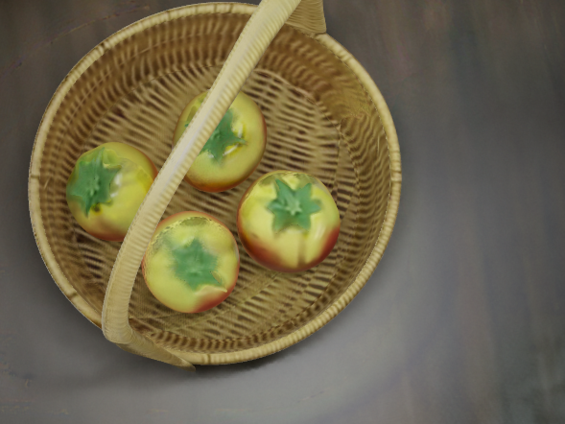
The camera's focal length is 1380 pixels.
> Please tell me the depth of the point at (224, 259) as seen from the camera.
Around 0.947 meters.
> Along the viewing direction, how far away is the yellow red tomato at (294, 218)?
Around 0.948 meters.
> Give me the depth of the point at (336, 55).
Around 0.952 meters.
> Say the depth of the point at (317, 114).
Around 1.020 meters.
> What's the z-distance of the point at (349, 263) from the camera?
Around 1.002 meters.
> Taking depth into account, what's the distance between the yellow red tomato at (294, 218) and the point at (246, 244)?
Around 0.042 meters.
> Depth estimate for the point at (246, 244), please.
Around 0.966 meters.
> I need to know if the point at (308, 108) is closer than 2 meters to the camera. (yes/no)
Yes.
